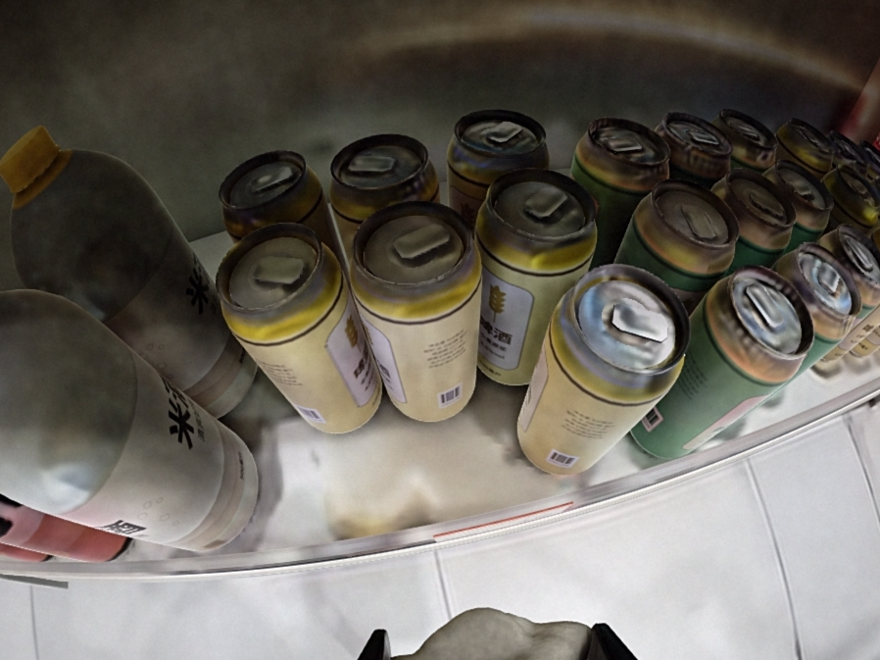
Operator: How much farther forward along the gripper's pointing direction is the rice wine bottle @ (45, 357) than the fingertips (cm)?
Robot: 4.3 cm.
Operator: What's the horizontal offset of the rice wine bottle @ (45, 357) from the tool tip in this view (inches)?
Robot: Something like 6.4 in left.
